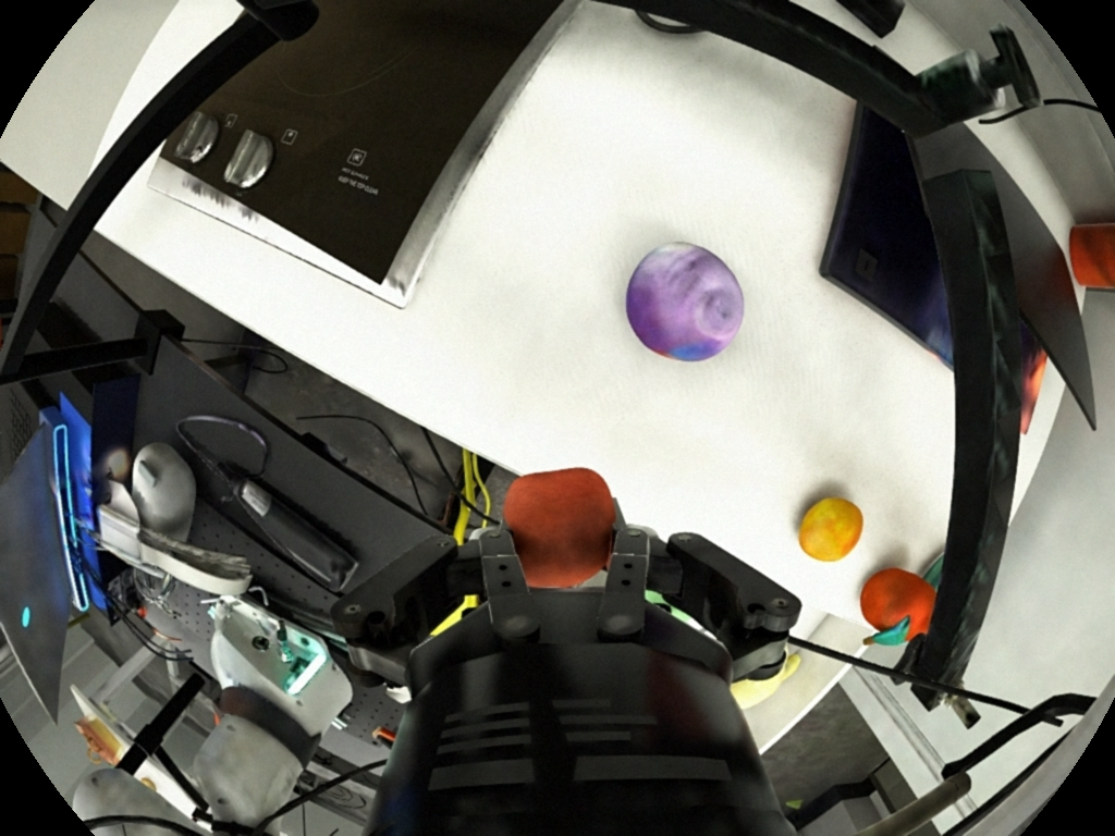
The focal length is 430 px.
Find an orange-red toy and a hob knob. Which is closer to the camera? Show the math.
Orange-red toy: at (574, 540), depth ≈ 15.2 cm
Hob knob: at (197, 146), depth ≈ 21.1 cm
Compare the depths: 15.2 < 21.1
Closer: orange-red toy
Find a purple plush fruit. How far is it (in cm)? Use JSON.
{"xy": [679, 305], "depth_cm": 19.7}
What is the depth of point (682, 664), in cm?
6.4
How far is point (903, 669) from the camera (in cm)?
16.9
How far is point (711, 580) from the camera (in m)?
0.13
